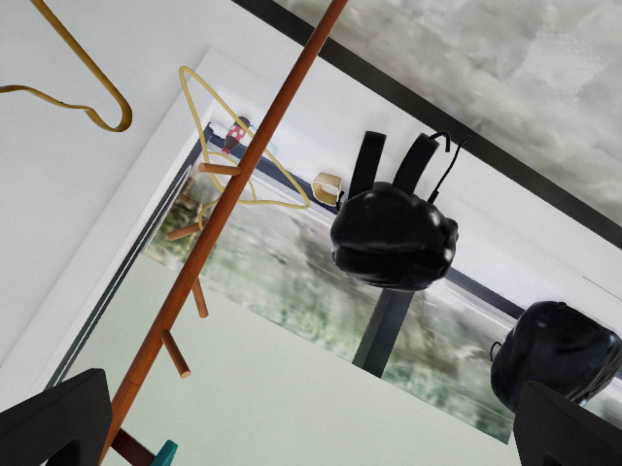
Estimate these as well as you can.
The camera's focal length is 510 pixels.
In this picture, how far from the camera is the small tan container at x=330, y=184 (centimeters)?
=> 173.9 cm or so.
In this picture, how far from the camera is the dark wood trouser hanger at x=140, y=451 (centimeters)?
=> 79.8 cm or so.
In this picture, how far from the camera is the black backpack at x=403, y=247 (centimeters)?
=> 155.2 cm or so.
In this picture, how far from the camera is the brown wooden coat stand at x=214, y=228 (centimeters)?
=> 93.8 cm or so.
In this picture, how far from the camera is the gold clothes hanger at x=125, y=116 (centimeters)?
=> 57.9 cm or so.
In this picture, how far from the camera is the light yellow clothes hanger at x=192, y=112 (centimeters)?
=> 93.5 cm or so.
